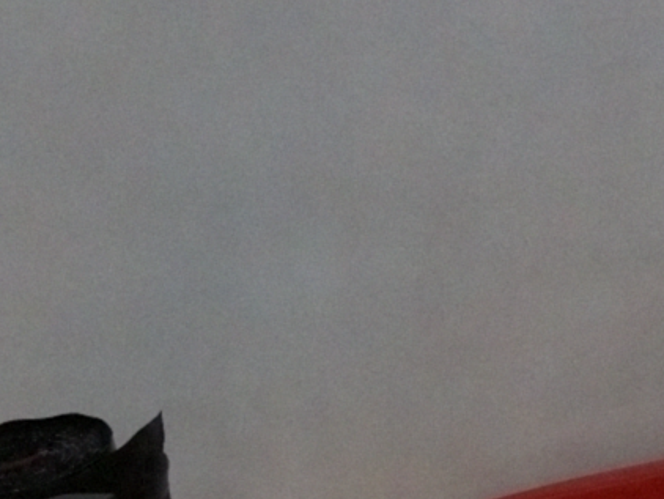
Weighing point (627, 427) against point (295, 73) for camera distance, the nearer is point (295, 73).
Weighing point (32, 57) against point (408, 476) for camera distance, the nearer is point (32, 57).
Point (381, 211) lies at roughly 34.0 cm from the camera.
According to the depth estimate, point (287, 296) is 33.7 cm from the camera.
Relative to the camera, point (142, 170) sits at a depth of 31.9 cm.
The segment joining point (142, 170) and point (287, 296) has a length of 8.4 cm.
